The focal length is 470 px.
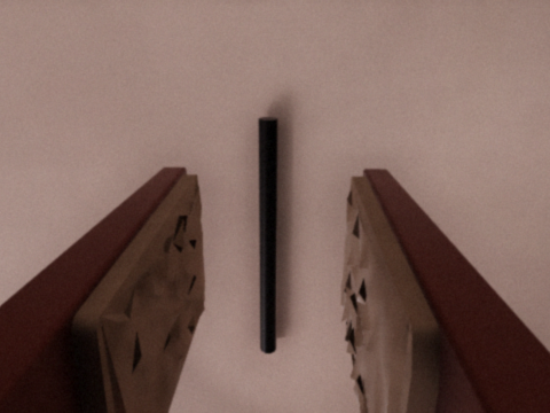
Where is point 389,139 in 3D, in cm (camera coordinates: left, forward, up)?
(-2.4, 9.8, 1.4)

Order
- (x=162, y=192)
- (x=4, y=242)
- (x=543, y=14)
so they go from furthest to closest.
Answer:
(x=4, y=242) > (x=543, y=14) > (x=162, y=192)

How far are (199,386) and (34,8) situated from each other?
3.77 inches

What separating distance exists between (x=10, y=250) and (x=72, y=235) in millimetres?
16

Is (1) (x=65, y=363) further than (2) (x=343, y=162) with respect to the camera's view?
No

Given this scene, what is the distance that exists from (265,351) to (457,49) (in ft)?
0.258

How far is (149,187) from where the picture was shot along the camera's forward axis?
0.061 metres

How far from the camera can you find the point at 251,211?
105 millimetres

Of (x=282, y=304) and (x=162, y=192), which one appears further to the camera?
(x=282, y=304)

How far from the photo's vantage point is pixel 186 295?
6.3 cm

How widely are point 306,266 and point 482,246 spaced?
1.56 inches

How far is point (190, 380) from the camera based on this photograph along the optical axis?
122 millimetres

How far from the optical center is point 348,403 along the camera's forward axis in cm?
12.3

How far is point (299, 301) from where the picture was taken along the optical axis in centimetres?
11.3

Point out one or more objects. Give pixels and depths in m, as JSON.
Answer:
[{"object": "black rod", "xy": [270, 230], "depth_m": 0.102}]

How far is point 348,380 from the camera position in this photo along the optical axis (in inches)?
4.74

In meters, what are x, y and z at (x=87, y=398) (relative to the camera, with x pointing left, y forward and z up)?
(0.015, 0.036, -0.015)

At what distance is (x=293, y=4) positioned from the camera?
8.9cm
